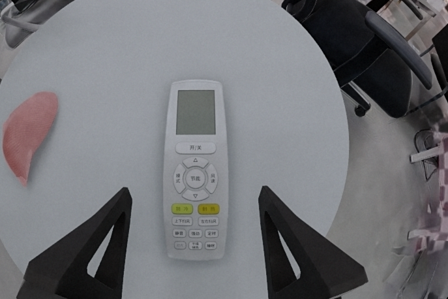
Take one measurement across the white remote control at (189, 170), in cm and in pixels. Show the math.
Actual size ~ 5.0 cm
Opposite edges: (163, 170), (228, 170)
Apparent size = 228 - 163 = 65 px
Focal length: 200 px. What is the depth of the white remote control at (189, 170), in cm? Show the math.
Distance = focal length * actual size / apparent size = 200 * 5.0 / 65 = 15.4 cm
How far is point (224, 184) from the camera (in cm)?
15.1
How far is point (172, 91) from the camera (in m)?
0.173
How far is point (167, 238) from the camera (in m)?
0.140
